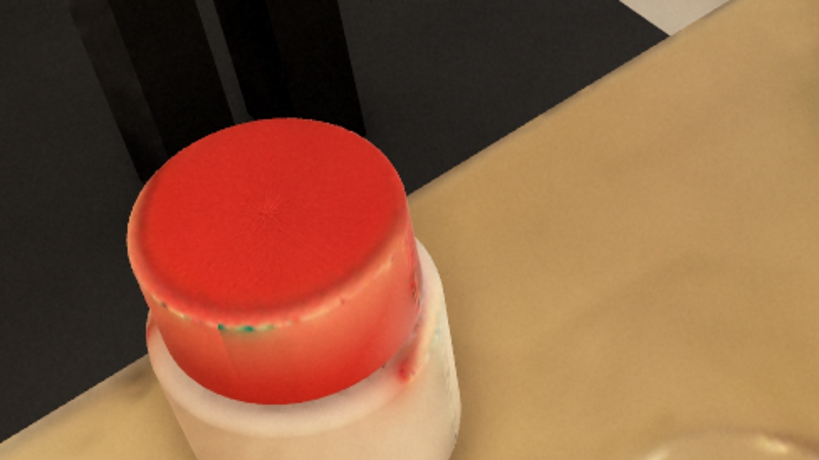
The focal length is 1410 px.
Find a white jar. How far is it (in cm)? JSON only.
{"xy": [292, 454], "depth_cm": 20.4}
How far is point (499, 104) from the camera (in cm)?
103.8
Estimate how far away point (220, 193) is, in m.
0.199
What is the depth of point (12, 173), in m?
1.022
